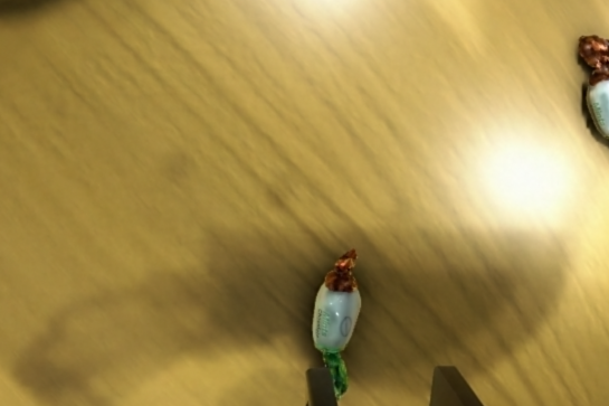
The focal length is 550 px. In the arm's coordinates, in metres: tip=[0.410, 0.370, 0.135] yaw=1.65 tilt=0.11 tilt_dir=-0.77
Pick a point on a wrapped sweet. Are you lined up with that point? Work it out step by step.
Wrapped sweet: pixel (331, 301)
Where the gripper would land: (367, 326)
Gap right in the picture ≈ -0.016 m
Gap up in the picture ≈ 0.017 m
Picture right, in the arm's axes = (cos(yaw), sin(yaw)) = (cos(1.65), sin(1.65)) = (-0.079, 0.997)
Picture up, in the arm's axes = (-sin(yaw), cos(yaw)) = (-0.997, -0.079)
Move = gap right × picture right + gap up × picture up = -0.016 × (-0.079, 0.997) + 0.017 × (-0.997, -0.079) = (-0.016, -0.017) m
Goal = tip + move = (0.410, 0.370) + (-0.016, -0.017) = (0.394, 0.353) m
Distance to move = √((-0.016)² + (-0.017)²) = 0.023 m
Lined up (within 0.02 m)? 0.023 ≥ 0.02, so no
